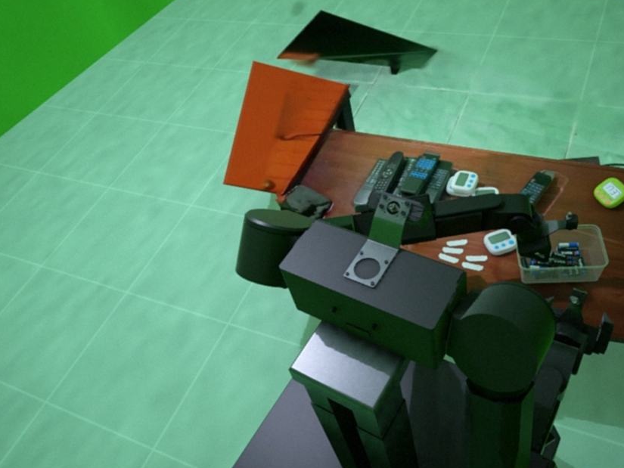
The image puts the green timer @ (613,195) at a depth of 146 cm.
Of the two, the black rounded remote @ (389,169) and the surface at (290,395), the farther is the black rounded remote @ (389,169).
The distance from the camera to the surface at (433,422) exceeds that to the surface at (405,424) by 27 cm.
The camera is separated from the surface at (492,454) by 82 cm.
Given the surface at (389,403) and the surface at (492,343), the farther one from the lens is the surface at (389,403).
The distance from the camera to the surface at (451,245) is 149 cm.
